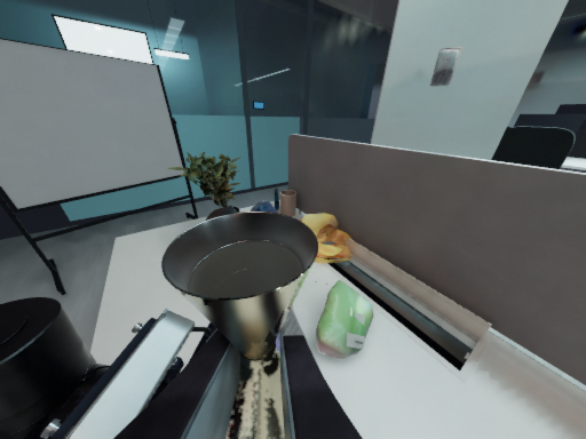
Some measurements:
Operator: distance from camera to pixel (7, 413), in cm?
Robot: 11.5 cm.
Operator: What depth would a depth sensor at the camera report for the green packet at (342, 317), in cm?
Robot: 38.4 cm.
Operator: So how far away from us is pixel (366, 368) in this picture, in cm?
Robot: 35.4 cm.
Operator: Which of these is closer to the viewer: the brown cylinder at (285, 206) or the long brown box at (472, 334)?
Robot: The long brown box.
